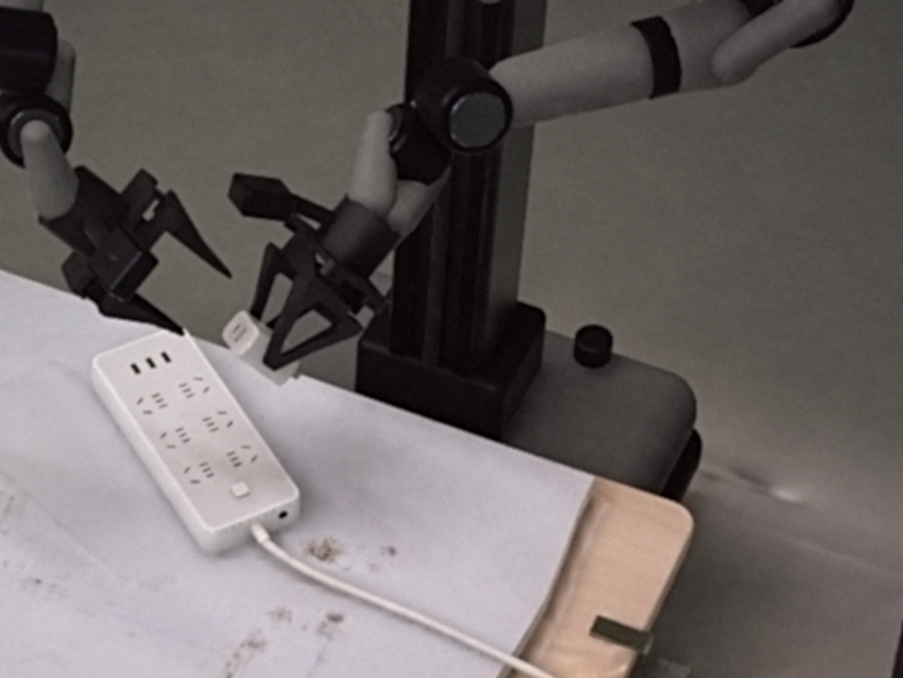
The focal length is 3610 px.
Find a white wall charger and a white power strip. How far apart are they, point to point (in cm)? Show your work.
White wall charger: at (242, 334), depth: about 283.0 cm
White power strip: at (195, 443), depth: about 292.3 cm
Offset across the image: about 9.4 cm
Depth offset = 292.3 - 283.0 = 9.3 cm
Total distance = sqrt(offset across the image^2 + depth offset^2) = sqrt(9.4^2 + 9.3^2) = 13.2 cm
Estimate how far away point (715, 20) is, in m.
2.832
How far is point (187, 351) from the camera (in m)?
2.988
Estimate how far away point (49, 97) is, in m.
2.703
